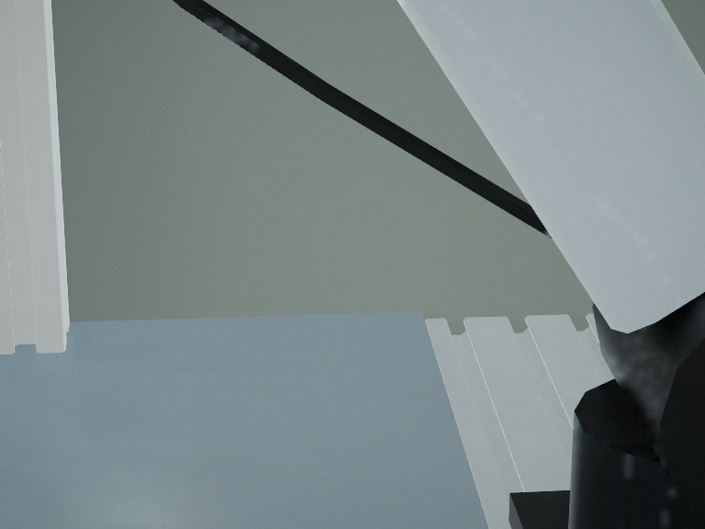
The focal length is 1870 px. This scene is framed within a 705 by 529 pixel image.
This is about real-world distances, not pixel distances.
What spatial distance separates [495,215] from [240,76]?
0.138 metres

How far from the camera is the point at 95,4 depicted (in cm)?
83.2

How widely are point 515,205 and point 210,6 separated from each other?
0.361ft

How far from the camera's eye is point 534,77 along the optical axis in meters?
0.518

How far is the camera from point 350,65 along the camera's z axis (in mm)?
852

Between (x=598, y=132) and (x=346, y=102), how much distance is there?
81 mm

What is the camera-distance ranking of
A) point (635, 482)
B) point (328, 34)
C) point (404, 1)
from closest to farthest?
point (404, 1)
point (635, 482)
point (328, 34)

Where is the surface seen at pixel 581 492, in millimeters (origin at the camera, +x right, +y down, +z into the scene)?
(72, 72, 587)

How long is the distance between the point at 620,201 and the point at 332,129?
0.342m

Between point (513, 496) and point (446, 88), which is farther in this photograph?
point (446, 88)

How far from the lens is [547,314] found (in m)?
0.904

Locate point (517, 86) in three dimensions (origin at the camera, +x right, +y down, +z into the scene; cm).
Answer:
(4.6, -4.9, 51.8)

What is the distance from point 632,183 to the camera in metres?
0.532

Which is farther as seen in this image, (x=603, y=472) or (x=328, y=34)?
(x=328, y=34)

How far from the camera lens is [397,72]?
2.804 feet

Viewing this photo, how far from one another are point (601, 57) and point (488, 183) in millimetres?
68

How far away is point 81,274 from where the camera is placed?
87.7 cm

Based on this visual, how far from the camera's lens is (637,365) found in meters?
0.567

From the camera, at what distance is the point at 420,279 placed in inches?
35.12

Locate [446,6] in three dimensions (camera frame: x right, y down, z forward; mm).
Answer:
(26, -70, 509)

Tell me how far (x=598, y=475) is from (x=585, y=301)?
33.2 centimetres

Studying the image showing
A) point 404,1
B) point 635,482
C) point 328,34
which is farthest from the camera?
point 328,34

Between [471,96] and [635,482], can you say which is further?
[635,482]
